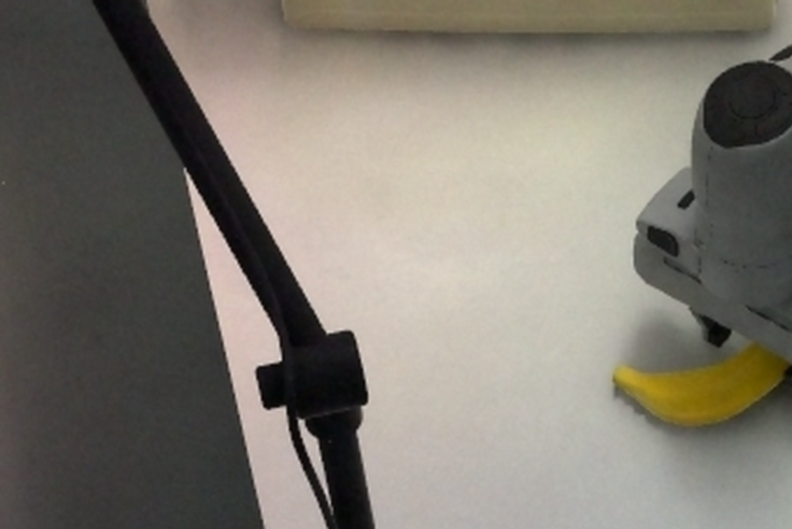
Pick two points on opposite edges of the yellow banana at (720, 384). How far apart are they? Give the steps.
True size: about 11.2 cm
Endpoints: (636, 400), (782, 374)
Size in pixels = sqrt((782 - 636)^2 + (400 - 374)^2) = 148 px
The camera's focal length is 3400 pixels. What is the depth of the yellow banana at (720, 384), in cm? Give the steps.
Distance = focal length * true size / size in pixels = 3400 * 11.2 / 148 = 257.3 cm
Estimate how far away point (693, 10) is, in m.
2.763
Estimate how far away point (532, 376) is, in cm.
258.8
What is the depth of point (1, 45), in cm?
381.1
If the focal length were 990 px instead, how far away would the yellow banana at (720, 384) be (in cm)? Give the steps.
Distance = focal length * true size / size in pixels = 990 * 11.2 / 148 = 74.9 cm
